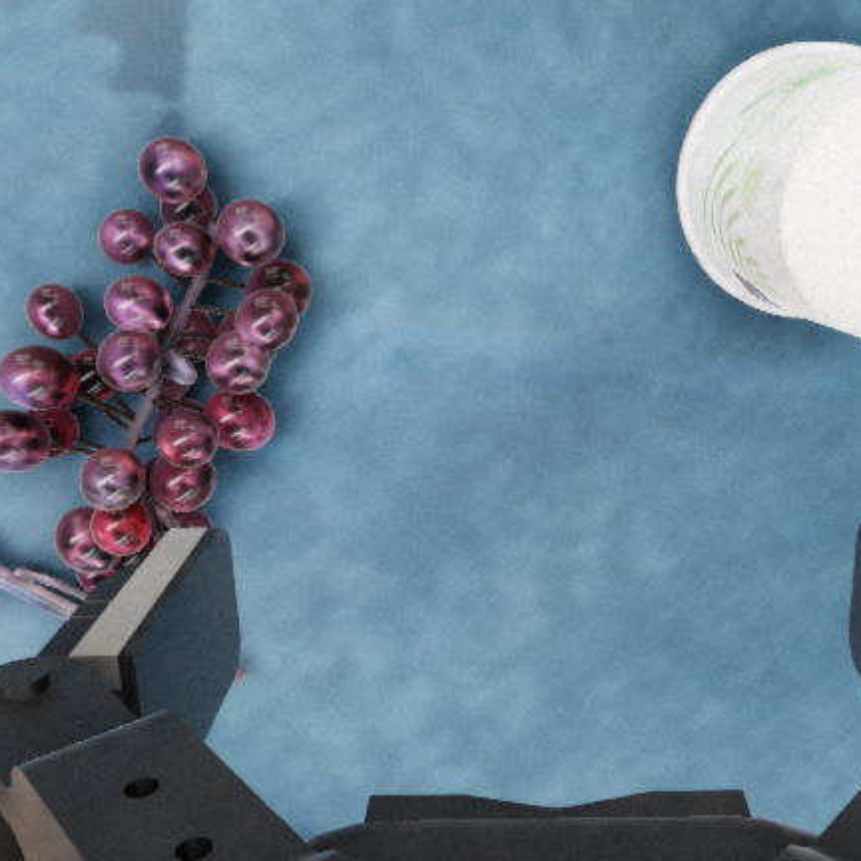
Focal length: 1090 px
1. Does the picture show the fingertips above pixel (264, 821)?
Yes.
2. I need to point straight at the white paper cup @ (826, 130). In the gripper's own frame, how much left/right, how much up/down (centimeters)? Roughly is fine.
Right: 6 cm / up: 6 cm.
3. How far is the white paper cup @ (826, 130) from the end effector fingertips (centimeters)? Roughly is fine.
12 cm.
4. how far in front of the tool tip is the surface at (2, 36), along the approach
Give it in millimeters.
172 mm.
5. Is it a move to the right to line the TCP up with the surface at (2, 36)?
No.
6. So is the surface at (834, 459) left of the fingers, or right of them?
Right.
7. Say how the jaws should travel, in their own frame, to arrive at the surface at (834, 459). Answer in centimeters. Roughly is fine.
Right: 9 cm / down: 4 cm / forward: 17 cm.
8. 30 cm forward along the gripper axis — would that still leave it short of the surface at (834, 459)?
No.
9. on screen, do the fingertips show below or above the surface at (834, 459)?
Below.
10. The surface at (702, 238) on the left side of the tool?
No.
